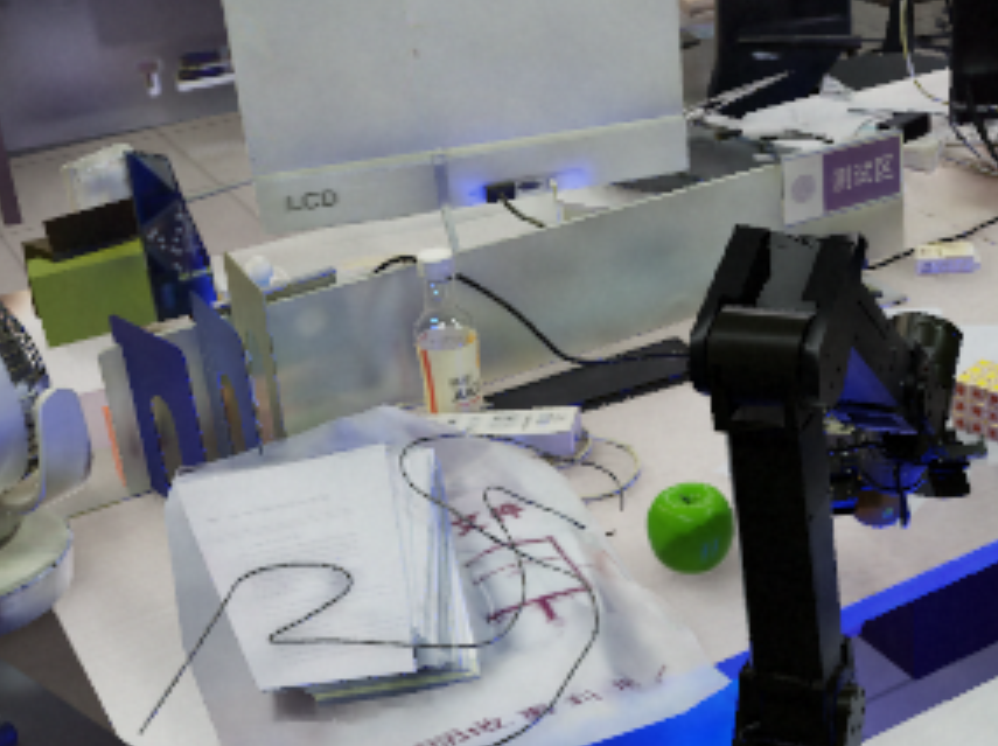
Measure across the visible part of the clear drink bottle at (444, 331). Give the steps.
True span ≈ 14.3 cm
Edge pixels: (438, 280), (455, 412)
Apparent span = √((455 − 438)² + (412 − 280)²) = 133 px
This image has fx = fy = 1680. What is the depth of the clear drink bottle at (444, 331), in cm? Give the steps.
Distance from the camera = focal length × true span ÷ apparent span = 1680 × 14.3 ÷ 133 = 180.6 cm
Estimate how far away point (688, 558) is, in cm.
147.3
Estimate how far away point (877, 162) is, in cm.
208.3
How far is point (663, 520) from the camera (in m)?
1.47
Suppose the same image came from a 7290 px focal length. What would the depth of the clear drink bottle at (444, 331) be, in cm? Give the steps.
Distance from the camera = focal length × true span ÷ apparent span = 7290 × 14.3 ÷ 133 = 783.8 cm
